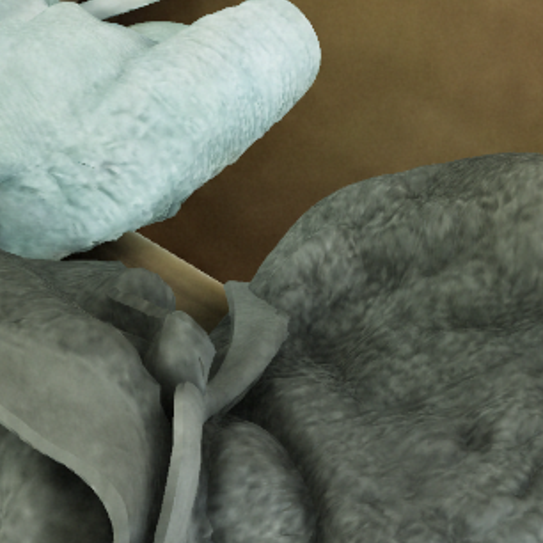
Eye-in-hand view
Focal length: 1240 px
Which one is more in the foreground, the spot at pixel column 157, row 401 or the spot at pixel column 132, row 165? Reply in plain English.
Answer: That would be the spot at pixel column 157, row 401.
Where along the depth axis is the spot at pixel column 94, row 350, counting from the camera? Reply in plain English.
Answer: 22.6cm.
More than 10cm between the camera and the spot at pixel column 526, row 506? (Y/N)
Answer: Y.
depth from camera for the spot at pixel column 519, row 93
Reply in plain English.
Answer: Somewhere near 55.4cm.
Could you tell me how far apart the spot at pixel column 519, row 93 and the spot at pixel column 526, row 506 really are? Reply in plain English.
Answer: roughly 35.4cm
I'd like the distance from the camera to the spot at pixel column 345, row 467. Reply in plain English.
Answer: 23.5cm from the camera.
